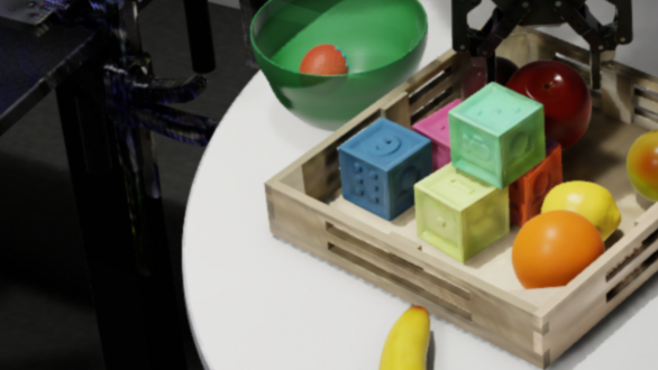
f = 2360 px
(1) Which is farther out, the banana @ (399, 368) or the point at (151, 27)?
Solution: the point at (151, 27)
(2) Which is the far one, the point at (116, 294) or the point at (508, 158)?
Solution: the point at (116, 294)
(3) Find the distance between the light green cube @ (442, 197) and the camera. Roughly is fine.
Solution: 1.8 metres
